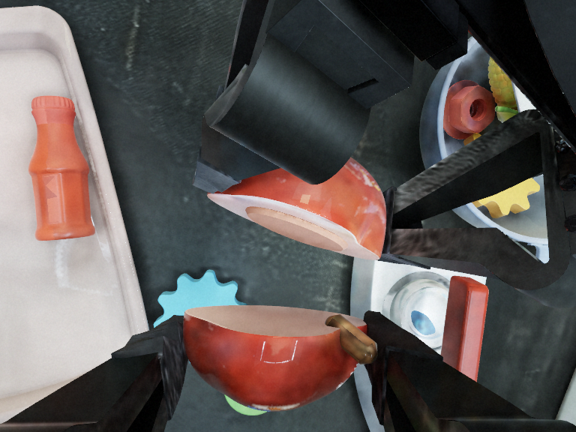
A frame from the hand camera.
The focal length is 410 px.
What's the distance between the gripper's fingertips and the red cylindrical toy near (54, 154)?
roughly 14.8 centimetres
